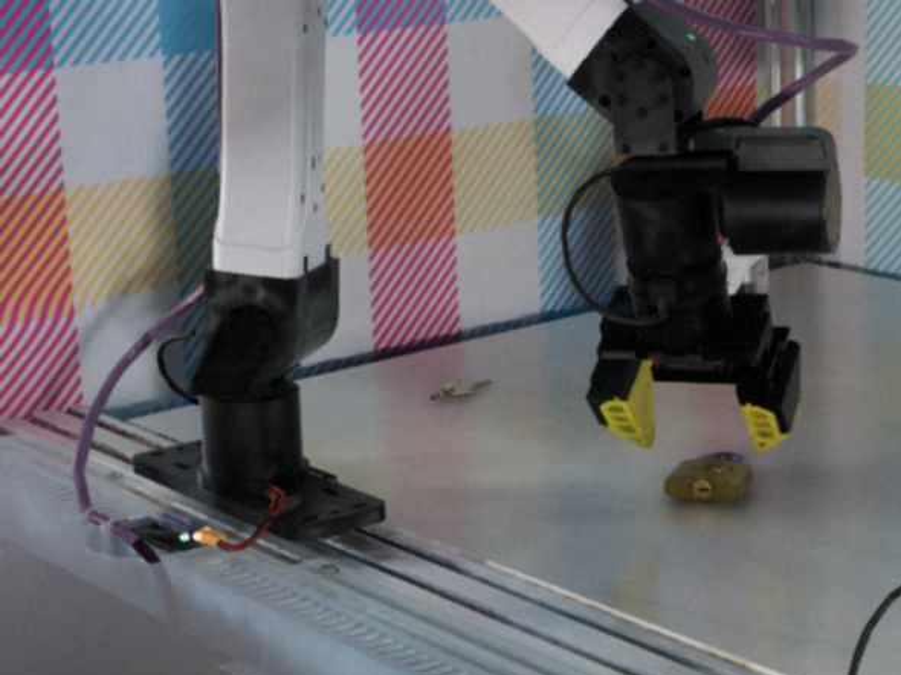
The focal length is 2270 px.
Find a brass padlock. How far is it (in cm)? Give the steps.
Pixel: (689, 486)
Endpoints: (667, 477), (752, 477)
Size in pixels = 752 − 667 = 85 px
True size ≈ 5.5 cm
Depth = focal length × true size ÷ size in pixels = 2270 × 5.5 ÷ 85 = 146.9 cm
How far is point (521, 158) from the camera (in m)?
1.925
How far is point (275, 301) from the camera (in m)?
1.354
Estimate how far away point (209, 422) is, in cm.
139.5
